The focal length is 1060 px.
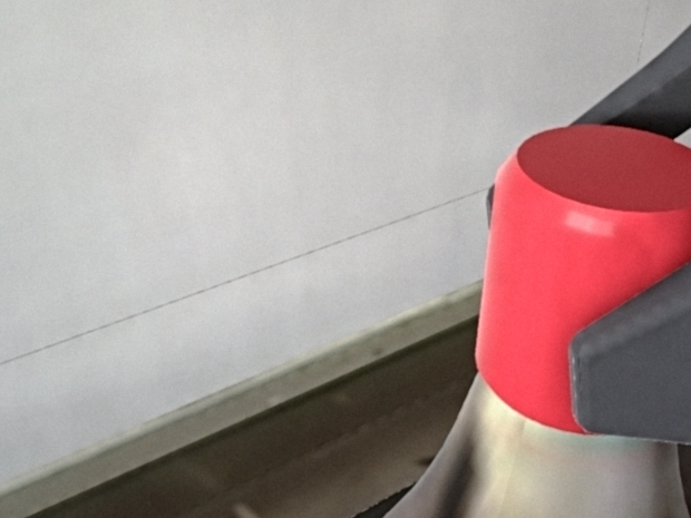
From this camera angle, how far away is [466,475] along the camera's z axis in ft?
0.509

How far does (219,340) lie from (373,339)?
10.1 centimetres

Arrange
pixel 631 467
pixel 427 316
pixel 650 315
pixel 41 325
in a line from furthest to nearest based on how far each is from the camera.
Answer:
pixel 427 316 → pixel 41 325 → pixel 631 467 → pixel 650 315

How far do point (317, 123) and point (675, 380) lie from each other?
15.29 inches

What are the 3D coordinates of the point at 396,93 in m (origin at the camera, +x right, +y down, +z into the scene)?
(0.025, -0.081, 0.525)

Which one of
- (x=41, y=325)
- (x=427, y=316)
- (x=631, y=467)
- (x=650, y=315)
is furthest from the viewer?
(x=427, y=316)

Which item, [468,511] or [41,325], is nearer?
[468,511]

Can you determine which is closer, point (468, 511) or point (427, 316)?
point (468, 511)

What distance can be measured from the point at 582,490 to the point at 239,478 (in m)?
0.429

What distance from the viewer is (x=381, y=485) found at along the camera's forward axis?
1.829 ft

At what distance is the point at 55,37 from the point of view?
1.346 ft

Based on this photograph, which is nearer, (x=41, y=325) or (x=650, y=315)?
(x=650, y=315)

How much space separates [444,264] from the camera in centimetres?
60.6

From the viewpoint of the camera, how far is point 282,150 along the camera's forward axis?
0.498m

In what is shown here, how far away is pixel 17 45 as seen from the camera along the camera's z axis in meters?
0.403

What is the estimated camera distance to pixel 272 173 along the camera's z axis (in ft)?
1.642

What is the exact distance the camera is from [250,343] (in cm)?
54.0

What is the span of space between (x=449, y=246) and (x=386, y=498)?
150 millimetres

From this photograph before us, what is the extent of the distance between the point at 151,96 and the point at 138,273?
8.1cm

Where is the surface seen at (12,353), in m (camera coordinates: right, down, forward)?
(-0.139, 0.040, 0.459)

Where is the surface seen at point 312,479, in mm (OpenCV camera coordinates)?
(-17, 117, 561)

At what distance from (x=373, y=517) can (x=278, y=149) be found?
0.613ft

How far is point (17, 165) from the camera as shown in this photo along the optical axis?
42.3cm
